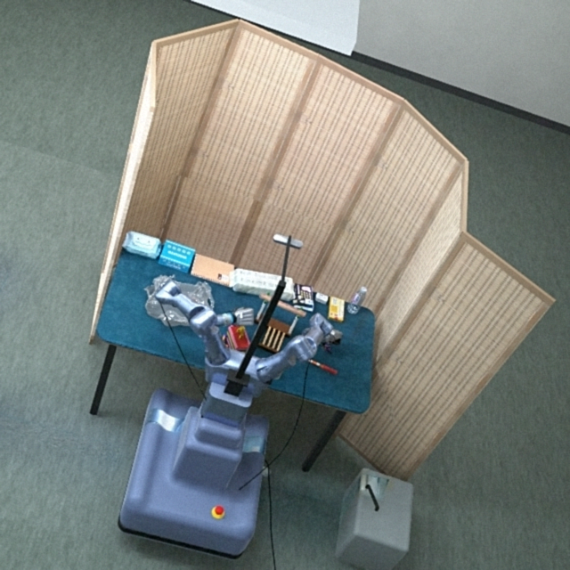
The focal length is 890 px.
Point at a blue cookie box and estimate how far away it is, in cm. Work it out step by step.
Pixel: (181, 255)
Opposite edges: (162, 251), (191, 261)
Span in pixels = √((191 - 162)² + (261 - 251)²) = 31 px
Real span ≈ 15.8 cm
Depth = focal length · real span / span in pixels = 890 · 15.8 / 31 = 453.6 cm
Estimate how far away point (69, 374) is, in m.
4.882
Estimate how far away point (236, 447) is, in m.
4.116
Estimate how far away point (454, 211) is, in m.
4.238
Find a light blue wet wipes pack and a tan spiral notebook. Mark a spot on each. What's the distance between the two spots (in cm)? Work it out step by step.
Light blue wet wipes pack: at (150, 245), depth ≈ 460.8 cm
Tan spiral notebook: at (210, 270), depth ≈ 468.2 cm
Offset across the image ≈ 33.3 cm
Depth offset = 468.2 - 460.8 = 7.4 cm
Distance = √(offset across the image² + depth offset²) = √(33.3² + 7.4²) = 34.1 cm
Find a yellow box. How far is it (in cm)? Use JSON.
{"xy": [335, 302], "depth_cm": 481.0}
